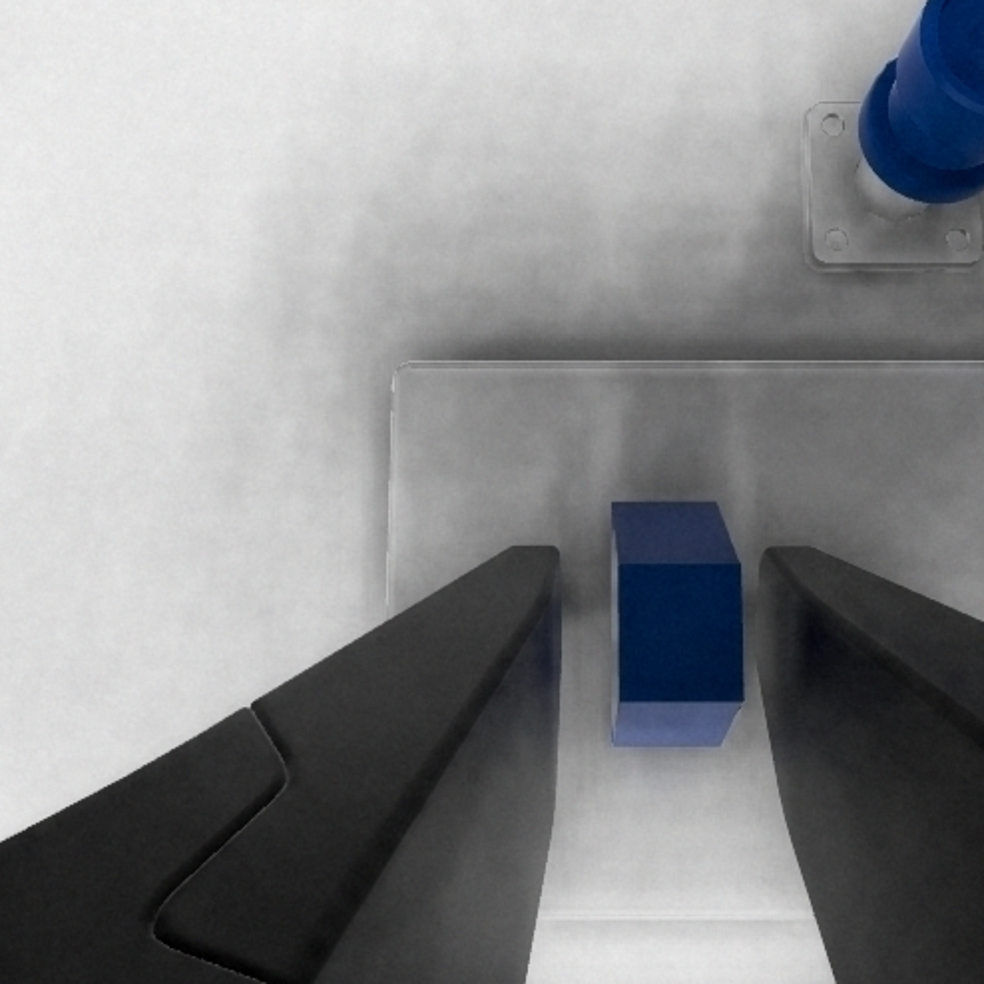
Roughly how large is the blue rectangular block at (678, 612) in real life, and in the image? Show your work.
Actual size ≈ 2.0 cm
Edge pixels: (678, 502), (678, 746)
Size in pixels = 746 - 502 = 244 px
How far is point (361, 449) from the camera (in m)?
0.09
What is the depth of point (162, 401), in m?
0.09
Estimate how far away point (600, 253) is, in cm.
9.2
